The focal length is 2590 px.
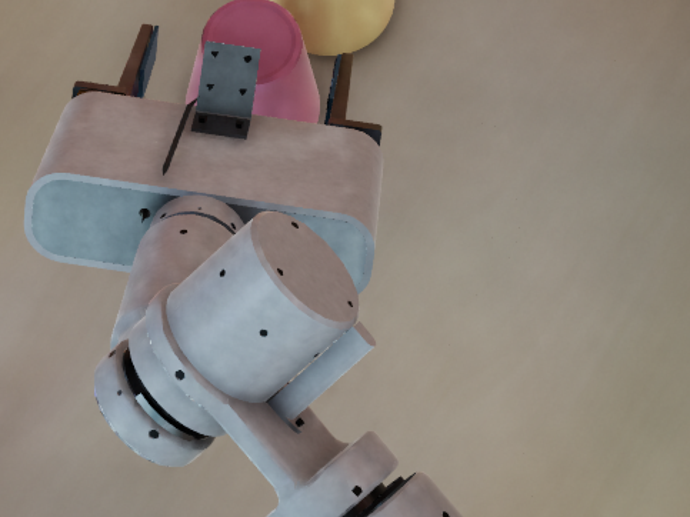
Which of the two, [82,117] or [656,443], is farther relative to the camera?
[656,443]

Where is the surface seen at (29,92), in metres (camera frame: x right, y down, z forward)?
(-0.178, -0.094, 1.460)

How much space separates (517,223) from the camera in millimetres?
1438

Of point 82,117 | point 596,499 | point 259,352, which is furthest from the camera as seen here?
point 596,499

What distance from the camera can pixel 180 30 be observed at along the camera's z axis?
147.6 centimetres

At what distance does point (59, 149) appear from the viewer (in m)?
1.214

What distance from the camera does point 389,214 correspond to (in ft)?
4.718

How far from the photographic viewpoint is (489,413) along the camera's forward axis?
139.8 centimetres

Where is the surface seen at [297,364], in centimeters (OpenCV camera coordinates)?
(-1.9, 4.3, 104.5)

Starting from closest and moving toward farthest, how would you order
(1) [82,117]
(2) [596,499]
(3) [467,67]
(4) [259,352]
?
(4) [259,352] < (1) [82,117] < (2) [596,499] < (3) [467,67]

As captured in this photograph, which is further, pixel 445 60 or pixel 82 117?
pixel 445 60

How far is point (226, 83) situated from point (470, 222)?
0.774ft

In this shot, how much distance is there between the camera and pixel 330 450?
1.074m

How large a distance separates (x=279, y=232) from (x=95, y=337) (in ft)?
1.249

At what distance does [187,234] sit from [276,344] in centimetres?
13.7

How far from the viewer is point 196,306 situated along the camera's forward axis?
3.413 ft

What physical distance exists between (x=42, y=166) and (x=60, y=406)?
22.2 centimetres

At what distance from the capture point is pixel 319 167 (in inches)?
48.23

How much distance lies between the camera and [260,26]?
54.57 inches

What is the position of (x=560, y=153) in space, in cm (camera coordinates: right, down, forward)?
(12.1, -5.9, 145.5)

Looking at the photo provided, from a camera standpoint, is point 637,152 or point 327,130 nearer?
point 327,130

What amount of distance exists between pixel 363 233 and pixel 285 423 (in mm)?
157

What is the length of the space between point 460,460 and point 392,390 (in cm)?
5.3
